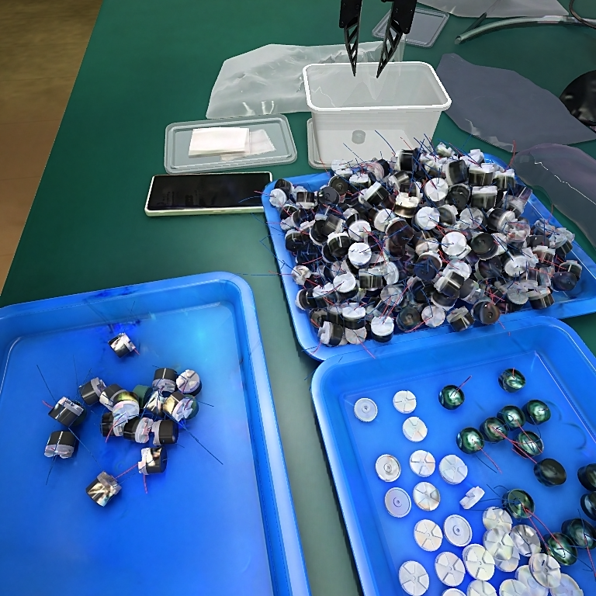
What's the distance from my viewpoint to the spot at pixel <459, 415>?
Around 0.336 meters
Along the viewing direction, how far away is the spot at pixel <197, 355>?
Around 0.368 meters
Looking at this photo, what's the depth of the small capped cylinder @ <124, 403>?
Around 0.303 meters
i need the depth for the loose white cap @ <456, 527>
Around 0.282 meters
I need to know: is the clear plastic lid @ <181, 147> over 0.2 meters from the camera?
Yes
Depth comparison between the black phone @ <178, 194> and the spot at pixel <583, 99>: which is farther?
The spot at pixel <583, 99>
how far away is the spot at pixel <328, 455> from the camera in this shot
Around 0.289 meters
